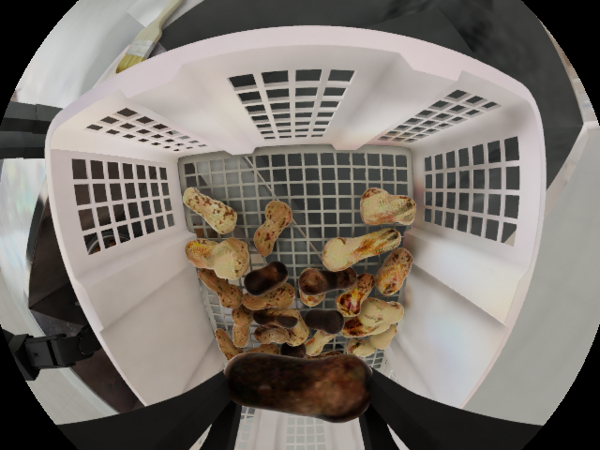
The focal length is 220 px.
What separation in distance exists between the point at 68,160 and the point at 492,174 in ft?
2.756

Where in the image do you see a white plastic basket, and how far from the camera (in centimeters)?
[457,273], 15.8 centimeters

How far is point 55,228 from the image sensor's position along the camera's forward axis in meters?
0.079

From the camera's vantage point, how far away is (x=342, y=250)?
21.8 centimetres

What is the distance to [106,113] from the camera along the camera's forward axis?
0.078 m

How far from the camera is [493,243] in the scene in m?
0.126

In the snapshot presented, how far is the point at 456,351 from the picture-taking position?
6.18 inches

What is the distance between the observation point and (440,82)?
0.072 meters

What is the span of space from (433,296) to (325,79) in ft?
0.776

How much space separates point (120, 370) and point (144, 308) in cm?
6.8

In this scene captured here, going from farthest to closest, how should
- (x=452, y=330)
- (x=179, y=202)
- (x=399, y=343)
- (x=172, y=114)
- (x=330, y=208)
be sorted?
(x=330, y=208) > (x=399, y=343) > (x=179, y=202) > (x=452, y=330) > (x=172, y=114)

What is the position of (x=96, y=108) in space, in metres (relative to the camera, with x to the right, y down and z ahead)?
(-0.110, -0.063, 0.068)

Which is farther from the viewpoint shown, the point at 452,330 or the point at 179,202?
the point at 179,202

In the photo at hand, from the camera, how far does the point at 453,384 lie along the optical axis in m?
0.147

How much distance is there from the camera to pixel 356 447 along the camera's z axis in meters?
0.201

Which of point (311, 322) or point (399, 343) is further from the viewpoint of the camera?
point (399, 343)

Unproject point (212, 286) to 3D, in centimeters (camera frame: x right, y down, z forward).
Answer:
(-10.3, 7.2, 23.5)

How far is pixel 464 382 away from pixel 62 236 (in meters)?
0.361

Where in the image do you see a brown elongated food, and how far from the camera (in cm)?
(267, 318), 23.5 cm
